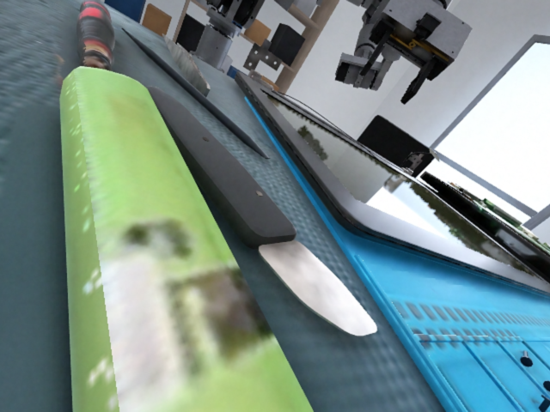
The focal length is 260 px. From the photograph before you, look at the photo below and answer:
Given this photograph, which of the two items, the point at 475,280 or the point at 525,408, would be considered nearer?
the point at 525,408

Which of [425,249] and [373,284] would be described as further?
[425,249]

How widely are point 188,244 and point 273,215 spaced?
0.138ft

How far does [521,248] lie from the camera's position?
34.4cm

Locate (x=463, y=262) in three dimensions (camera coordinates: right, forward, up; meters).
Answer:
(0.100, 0.138, -0.030)

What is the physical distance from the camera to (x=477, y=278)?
0.169 m

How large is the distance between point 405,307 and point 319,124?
24.5 centimetres

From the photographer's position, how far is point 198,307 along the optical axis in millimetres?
28

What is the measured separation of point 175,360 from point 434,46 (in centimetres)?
55.3

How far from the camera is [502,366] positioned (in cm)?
8.9

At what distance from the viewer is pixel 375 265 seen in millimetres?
97

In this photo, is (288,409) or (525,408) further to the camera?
(525,408)

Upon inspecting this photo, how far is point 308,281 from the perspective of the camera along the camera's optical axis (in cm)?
6.4

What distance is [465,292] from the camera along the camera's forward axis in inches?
5.19

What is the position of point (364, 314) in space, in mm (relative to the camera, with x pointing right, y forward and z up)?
(23, 66, -28)

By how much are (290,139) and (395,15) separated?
43.4cm

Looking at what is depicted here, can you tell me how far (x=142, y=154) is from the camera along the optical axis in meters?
0.045
